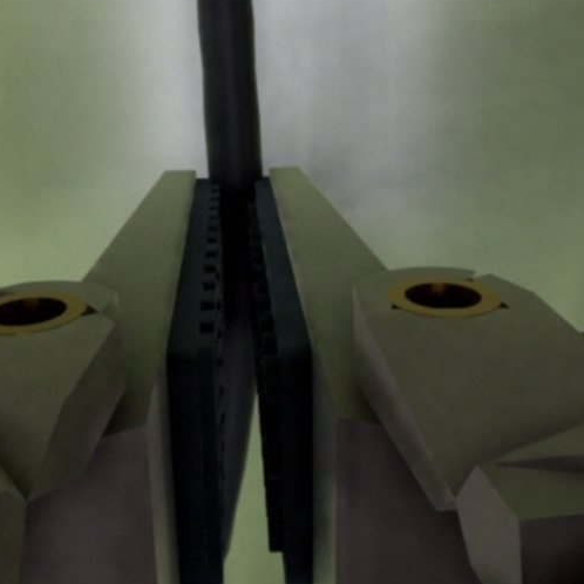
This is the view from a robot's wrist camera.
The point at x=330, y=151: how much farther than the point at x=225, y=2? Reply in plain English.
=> Approximately 1.7 inches.
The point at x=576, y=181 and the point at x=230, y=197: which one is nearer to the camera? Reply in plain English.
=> Looks like the point at x=230, y=197.
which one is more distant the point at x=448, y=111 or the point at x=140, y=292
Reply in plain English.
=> The point at x=448, y=111 is deeper.
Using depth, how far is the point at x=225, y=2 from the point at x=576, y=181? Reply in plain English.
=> Roughly 3.0 inches.
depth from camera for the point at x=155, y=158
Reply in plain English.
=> I'd say 5.1 inches.
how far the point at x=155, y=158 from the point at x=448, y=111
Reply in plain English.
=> Estimated: 2.0 inches.
